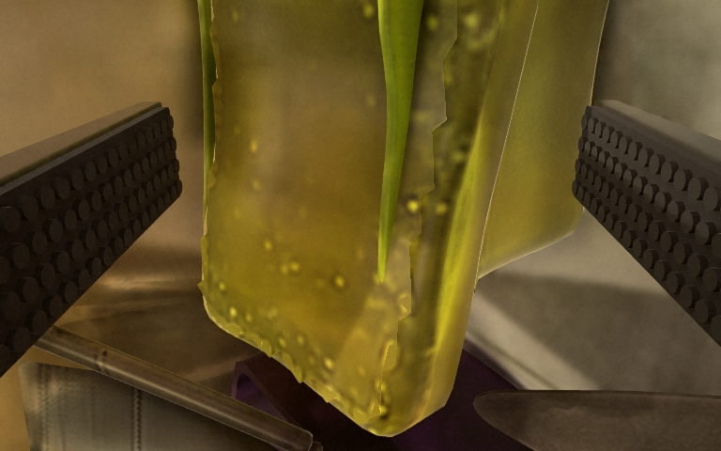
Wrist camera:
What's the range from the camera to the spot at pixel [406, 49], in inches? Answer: ~4.3 in
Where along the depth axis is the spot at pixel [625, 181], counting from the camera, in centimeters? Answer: ~9.5 cm
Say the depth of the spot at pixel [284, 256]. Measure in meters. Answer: ~0.139 m
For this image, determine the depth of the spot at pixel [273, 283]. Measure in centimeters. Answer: ~14.3 cm
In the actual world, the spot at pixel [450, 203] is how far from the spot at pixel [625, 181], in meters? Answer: ~0.034 m
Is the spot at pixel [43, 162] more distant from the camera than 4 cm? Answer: Yes
